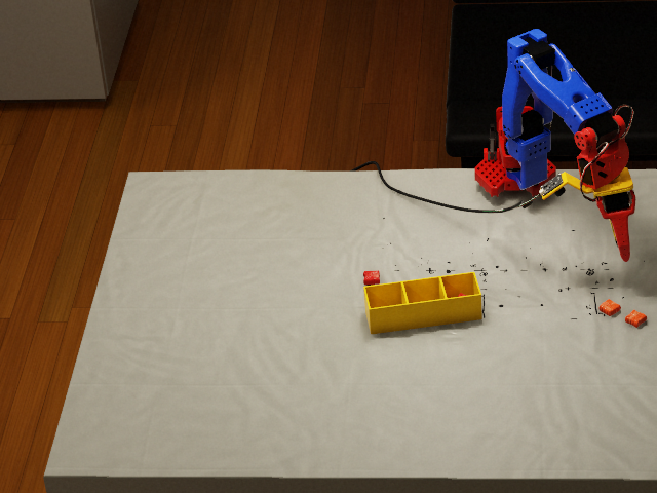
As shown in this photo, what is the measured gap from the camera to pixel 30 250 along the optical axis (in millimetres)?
4014

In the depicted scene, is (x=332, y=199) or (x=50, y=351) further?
(x=50, y=351)

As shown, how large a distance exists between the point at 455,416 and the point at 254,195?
546 mm

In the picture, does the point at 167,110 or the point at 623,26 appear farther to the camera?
the point at 167,110

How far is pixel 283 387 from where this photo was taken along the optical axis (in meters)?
2.466

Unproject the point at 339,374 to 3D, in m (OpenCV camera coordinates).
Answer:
(0.013, 0.157, 2.479)

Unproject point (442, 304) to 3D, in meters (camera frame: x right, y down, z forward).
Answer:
(0.143, 0.073, 2.524)

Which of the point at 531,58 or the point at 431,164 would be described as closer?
the point at 531,58

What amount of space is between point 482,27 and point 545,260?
1.145 m

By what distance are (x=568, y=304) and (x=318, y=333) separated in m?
0.319

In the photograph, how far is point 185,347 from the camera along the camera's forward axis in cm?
254.2

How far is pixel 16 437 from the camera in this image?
3.564 metres

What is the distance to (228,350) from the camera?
253.1cm

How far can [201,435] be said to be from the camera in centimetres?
240.5

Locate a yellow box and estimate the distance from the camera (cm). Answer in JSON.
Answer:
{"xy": [384, 306], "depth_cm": 251.6}

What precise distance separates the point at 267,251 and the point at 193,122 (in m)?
1.691

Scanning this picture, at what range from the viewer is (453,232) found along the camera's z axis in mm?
2699

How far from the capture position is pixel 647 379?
2433 millimetres
